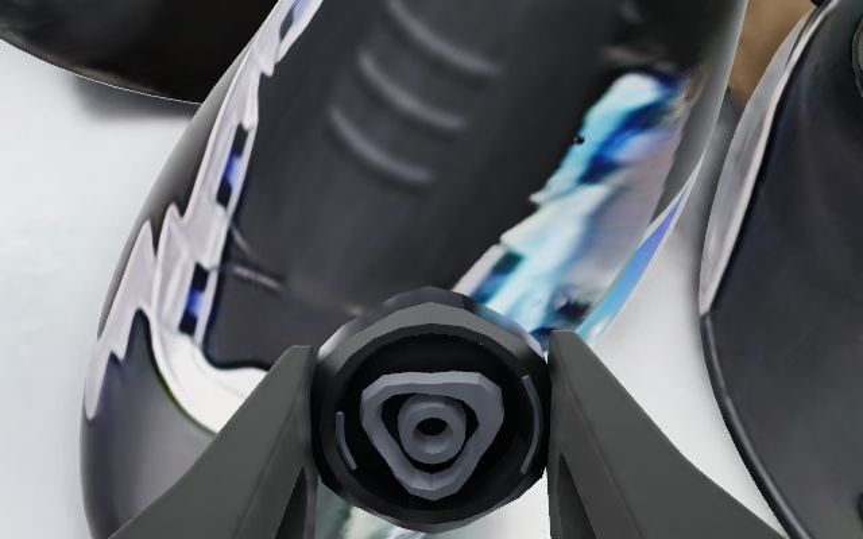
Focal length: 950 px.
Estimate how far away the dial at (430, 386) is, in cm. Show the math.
Real span ~ 3.2 cm
Edge pixels: (430, 285), (430, 534)
Span in pixels = 534 - 285 = 249 px
Distance from the camera = focal length * real span / span in pixels = 950 * 3.2 / 249 = 12.2 cm
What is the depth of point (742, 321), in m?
0.28
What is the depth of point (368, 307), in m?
0.23
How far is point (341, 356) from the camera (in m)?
0.11
